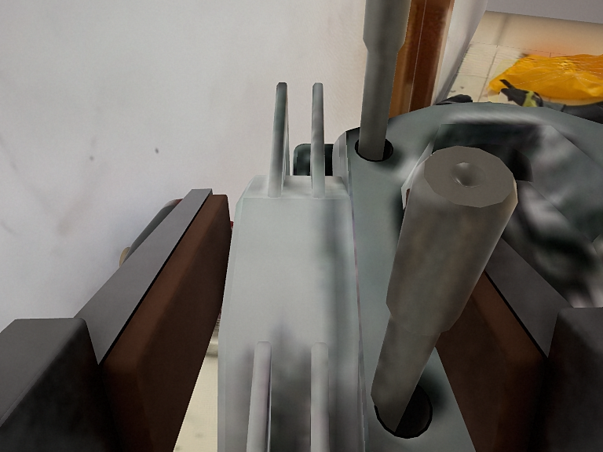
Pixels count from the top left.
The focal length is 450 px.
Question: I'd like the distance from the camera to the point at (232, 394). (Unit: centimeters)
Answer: I'd say 6.9 cm.

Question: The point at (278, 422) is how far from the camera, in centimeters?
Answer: That's 7.0 cm.

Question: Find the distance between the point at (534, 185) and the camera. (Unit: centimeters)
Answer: It's roughly 10.8 cm from the lens.

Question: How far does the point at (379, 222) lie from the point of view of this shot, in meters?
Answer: Its depth is about 0.082 m.

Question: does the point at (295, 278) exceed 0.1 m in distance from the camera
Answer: No.

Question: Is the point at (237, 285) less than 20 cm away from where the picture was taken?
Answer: Yes.

